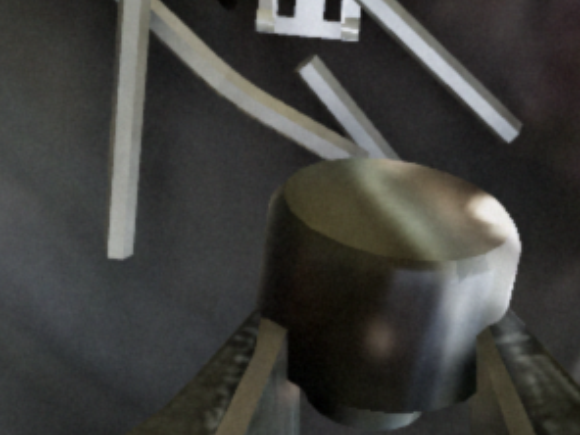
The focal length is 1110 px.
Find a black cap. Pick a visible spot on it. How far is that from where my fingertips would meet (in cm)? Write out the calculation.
Where the fingertips would meet: at (378, 296), depth ≈ 14.0 cm
Black cap: at (367, 314), depth ≈ 12.3 cm
Forward = object depth - fingertip depth = 12.3 - 14.0 = -1.7 cm
Right of the fingertips ≈ -0.1 cm
Down from the fingertips ≈ 0.0 cm
Straight-line distance = sqrt(forward^2 + right^2 + down^2) = sqrt((-1.7)^2 + (-0.1)^2 + 0.0^2) = 1.7 cm
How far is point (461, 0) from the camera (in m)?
0.172
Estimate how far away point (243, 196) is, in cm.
18.3
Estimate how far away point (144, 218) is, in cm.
18.4
